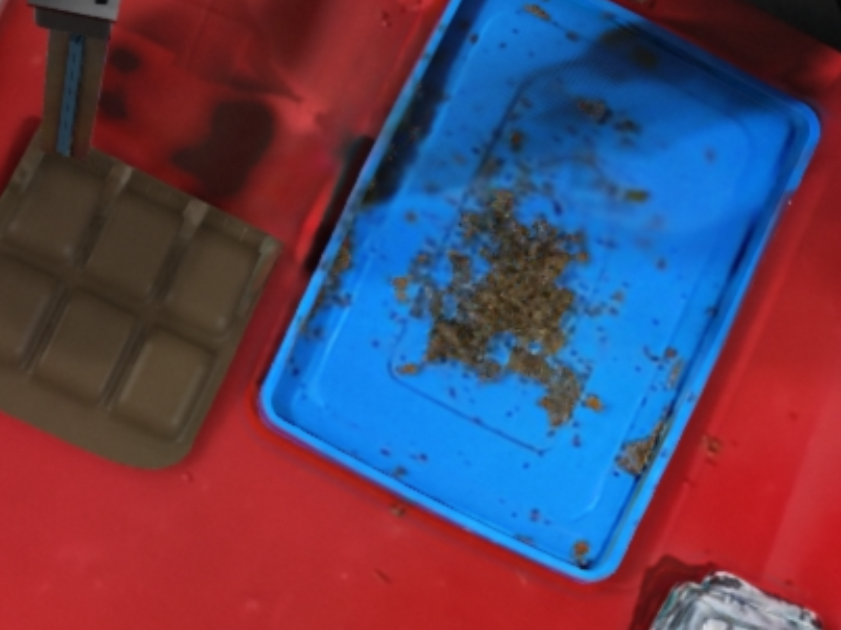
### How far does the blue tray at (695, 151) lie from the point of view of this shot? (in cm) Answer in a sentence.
It's about 72.8 cm away.

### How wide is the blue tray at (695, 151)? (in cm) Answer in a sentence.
It measures about 16.6 cm.

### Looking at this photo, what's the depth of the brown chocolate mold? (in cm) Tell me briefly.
Somewhere near 68.6 cm.

